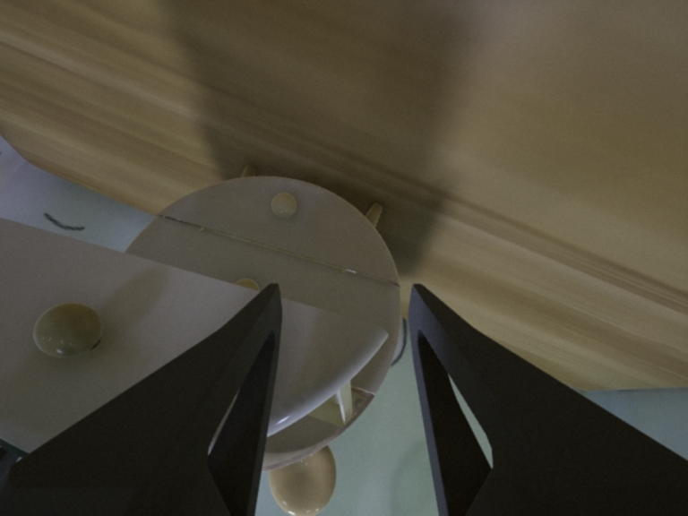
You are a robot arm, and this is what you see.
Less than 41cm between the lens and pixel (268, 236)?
Yes

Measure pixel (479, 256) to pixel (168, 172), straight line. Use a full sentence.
Pixel (168, 172) lies at a distance from pixel (479, 256) of about 37.5cm.

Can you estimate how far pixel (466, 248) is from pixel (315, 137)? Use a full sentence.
Going straight from pixel (315, 137) to pixel (466, 248) covers 18.1cm.

